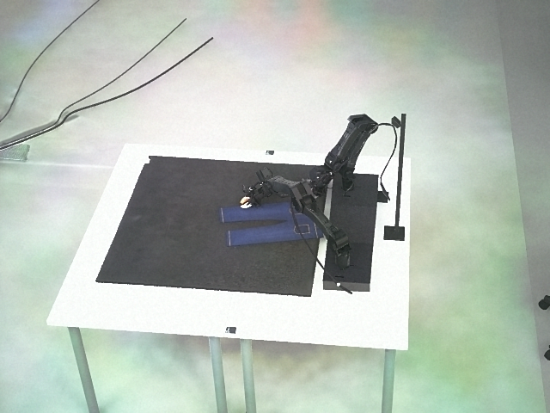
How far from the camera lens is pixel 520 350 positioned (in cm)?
478.3

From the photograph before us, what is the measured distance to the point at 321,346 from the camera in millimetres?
4855

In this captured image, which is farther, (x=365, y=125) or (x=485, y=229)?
(x=485, y=229)

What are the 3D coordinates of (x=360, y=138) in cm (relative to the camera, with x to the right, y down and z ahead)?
(41.6, -32.8, 447.4)

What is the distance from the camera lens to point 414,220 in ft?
18.48

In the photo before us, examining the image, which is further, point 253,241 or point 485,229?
point 485,229

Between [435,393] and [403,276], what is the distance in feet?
2.45

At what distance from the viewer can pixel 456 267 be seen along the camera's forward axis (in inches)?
208.43

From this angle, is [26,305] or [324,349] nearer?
[324,349]

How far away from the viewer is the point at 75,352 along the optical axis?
4245mm

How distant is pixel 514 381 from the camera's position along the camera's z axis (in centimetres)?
462.4

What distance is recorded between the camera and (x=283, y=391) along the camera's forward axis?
4630mm

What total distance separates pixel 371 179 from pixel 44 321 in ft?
6.44

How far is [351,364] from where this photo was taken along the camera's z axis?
475.1 cm

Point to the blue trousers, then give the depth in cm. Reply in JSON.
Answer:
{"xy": [275, 232], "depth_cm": 445.4}

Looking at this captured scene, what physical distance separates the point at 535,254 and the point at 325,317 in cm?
187.1

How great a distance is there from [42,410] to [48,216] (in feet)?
5.12

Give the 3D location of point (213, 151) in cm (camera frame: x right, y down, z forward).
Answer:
(-33.6, -30.3, 503.8)
